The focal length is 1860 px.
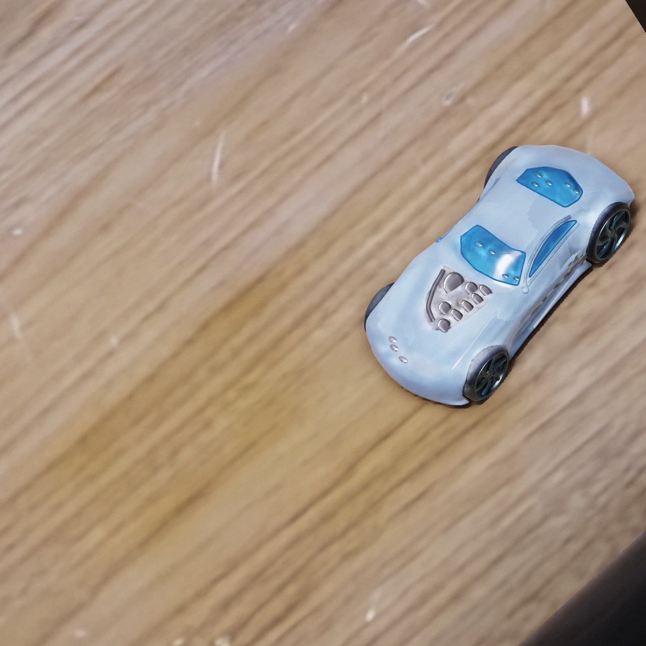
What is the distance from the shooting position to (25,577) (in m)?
0.435

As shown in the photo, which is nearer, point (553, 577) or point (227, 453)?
point (553, 577)

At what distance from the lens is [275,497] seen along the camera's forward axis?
0.433 m

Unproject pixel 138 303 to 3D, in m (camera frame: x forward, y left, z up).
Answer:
(0.472, 0.047, 0.005)

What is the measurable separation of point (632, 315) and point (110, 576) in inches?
5.38

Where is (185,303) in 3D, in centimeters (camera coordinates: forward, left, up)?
(46.9, 3.5, 0.5)

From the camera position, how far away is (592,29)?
490 millimetres

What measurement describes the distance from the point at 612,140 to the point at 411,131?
0.052 metres

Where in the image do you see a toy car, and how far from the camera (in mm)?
(475,301), 429 mm

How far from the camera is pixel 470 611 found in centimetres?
40.7

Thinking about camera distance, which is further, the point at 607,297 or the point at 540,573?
the point at 607,297

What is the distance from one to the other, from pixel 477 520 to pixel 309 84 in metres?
0.141

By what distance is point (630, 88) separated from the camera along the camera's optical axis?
47.7 centimetres

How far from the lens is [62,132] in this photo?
0.510 meters

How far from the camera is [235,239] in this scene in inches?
18.78

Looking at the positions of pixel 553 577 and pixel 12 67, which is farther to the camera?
pixel 12 67

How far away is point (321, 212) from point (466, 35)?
66mm

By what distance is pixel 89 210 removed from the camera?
0.493 meters
